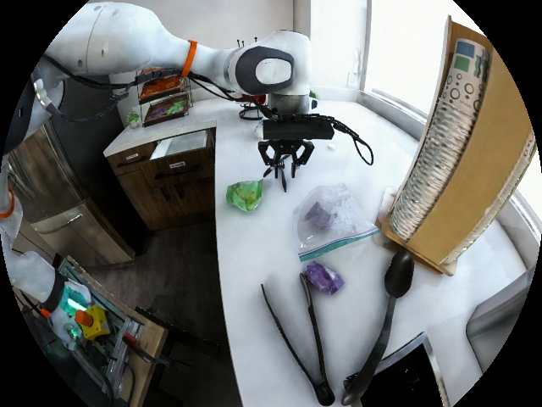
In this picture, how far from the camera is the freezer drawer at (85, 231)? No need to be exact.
80 cm
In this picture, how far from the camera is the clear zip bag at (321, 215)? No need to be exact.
36 cm
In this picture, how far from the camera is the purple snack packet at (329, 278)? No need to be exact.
29 cm
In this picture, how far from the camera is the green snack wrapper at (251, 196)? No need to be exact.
43 cm
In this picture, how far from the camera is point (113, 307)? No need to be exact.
32 cm
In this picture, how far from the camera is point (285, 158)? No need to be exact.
59 cm
